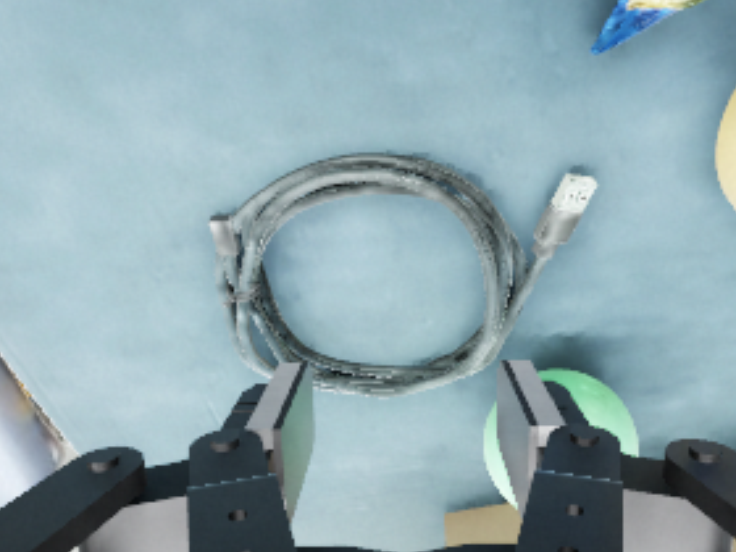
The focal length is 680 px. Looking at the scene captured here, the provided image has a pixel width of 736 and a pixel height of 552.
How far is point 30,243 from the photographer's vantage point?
270 mm

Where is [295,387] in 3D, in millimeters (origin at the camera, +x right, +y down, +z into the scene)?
(-14, 24, 141)

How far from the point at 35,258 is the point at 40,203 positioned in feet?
0.086

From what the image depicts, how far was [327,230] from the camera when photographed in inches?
10.28

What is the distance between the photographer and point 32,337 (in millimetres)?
298

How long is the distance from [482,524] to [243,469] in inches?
10.62

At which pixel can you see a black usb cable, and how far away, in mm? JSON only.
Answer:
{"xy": [495, 258], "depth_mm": 252}

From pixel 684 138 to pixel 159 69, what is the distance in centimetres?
17.9

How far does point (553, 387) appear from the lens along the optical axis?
5.76 inches

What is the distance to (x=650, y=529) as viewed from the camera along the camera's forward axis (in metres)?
0.106

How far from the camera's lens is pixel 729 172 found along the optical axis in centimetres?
22.5

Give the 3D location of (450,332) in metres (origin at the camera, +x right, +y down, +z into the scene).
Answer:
(0.037, 0.025, 0.288)

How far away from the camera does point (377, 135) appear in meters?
0.238

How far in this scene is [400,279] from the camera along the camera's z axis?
0.897 feet

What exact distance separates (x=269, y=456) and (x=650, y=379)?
232mm
